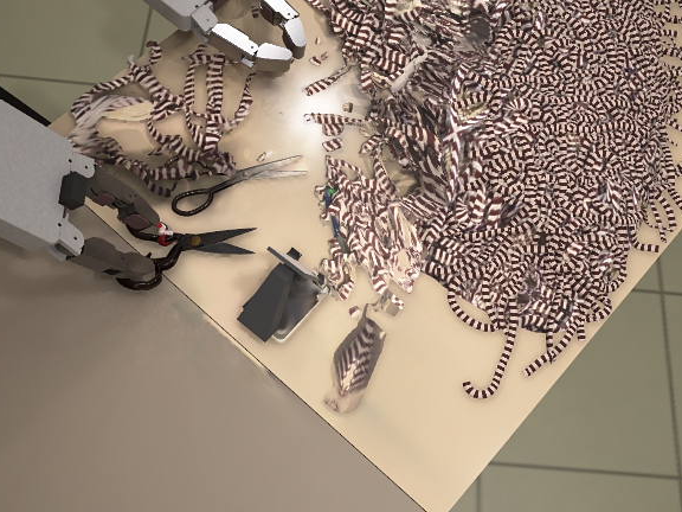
**From the camera's point of view, is point (188, 13) more than 90 centimetres away? (yes/no)**
yes

**Quick one: depth of the large black scissors at (208, 245) in cm? No need to be exact. Write numbers in words.**
one hundred thirty-two centimetres

**If I'm looking through this camera, how far away is the silver scissors at (257, 171) in cm? No need to be exact. Write numbers in words.**
one hundred thirty-nine centimetres

**How far are the black folding stand at (282, 285) and point (392, 272) from each other in cm? No need to be exact. Write numbers in words.**
eighteen centimetres

**The silver scissors at (257, 171) to the large black scissors at (208, 245), how far in cm? No need to be exact. Write numbers in words.**
fifteen centimetres

**How far back from the lens is the striped fabric at (348, 388) in cm? No need to be exact. Write numbers in words.**
one hundred twenty-five centimetres

